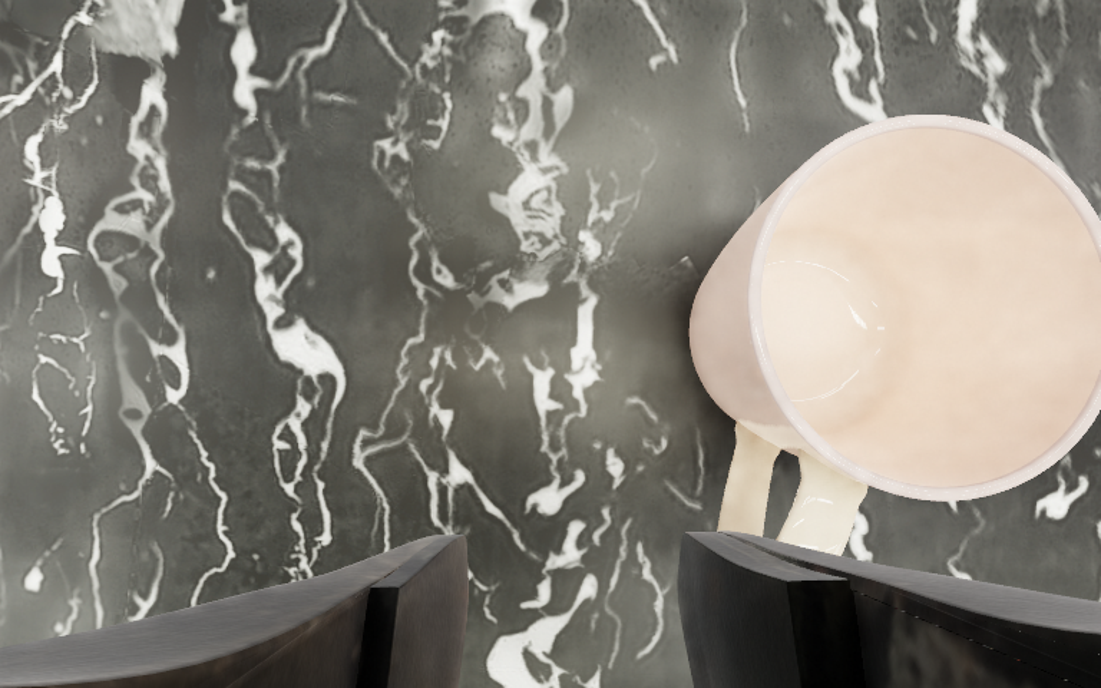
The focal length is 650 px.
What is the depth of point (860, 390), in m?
0.233
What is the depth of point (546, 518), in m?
0.234
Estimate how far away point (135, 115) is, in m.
0.236
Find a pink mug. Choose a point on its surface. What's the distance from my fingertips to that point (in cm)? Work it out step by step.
Where the fingertips would meet: at (583, 510), depth ≈ 9.4 cm
Pink mug: at (890, 252), depth ≈ 22.1 cm
Forward = object depth - fingertip depth = 22.1 - 9.4 = 12.7 cm
Right of the fingertips ≈ 11.1 cm
Down from the fingertips ≈ -5.5 cm
Distance = √(forward² + right² + down²) = √(12.7² + 11.1² + (-5.5)²) = 17.7 cm
